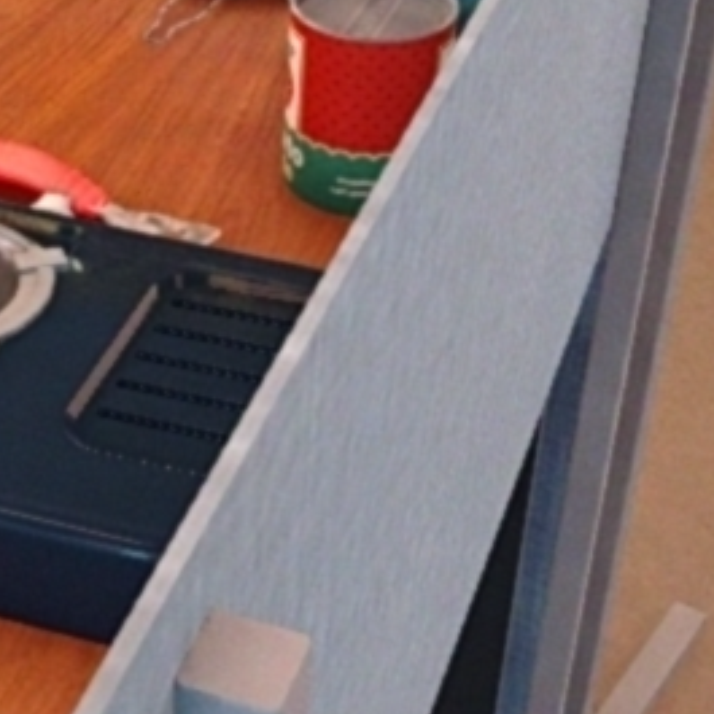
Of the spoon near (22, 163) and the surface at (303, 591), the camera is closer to the surface at (303, 591).
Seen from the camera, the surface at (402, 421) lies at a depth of 48.8 cm.
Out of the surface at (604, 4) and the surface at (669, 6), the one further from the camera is the surface at (669, 6).
